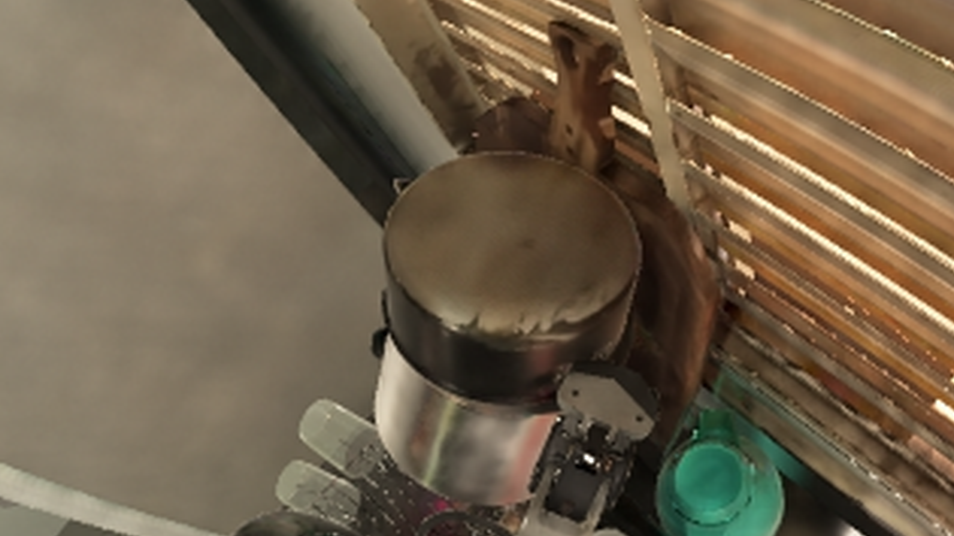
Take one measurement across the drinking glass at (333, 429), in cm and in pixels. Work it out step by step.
Physical span ≈ 9.7 cm
Opposite edges: (306, 409), (377, 463)
Apparent span = √((377 - 306)² + (463 - 409)²) = 89 px
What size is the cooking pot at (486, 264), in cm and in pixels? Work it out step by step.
Physical span ≈ 15.1 cm
Opposite edges: (385, 278), (635, 278)
Apparent span = 635 - 385 = 250 px
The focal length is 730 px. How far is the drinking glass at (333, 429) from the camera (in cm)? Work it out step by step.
Distance from the camera = focal length · physical span / apparent span = 730 · 9.7 / 89 = 79.6 cm
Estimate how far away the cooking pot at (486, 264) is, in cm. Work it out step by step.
Distance from the camera = focal length · physical span / apparent span = 730 · 15.1 / 250 = 44.1 cm
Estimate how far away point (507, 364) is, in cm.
42.1
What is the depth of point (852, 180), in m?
0.329
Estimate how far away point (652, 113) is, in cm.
40.0
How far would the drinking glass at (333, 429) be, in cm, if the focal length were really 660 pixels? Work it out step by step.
Distance from the camera = focal length · physical span / apparent span = 660 · 9.7 / 89 = 71.9 cm
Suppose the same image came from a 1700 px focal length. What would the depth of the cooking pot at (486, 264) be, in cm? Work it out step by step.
Distance from the camera = focal length · physical span / apparent span = 1700 · 15.1 / 250 = 102.7 cm
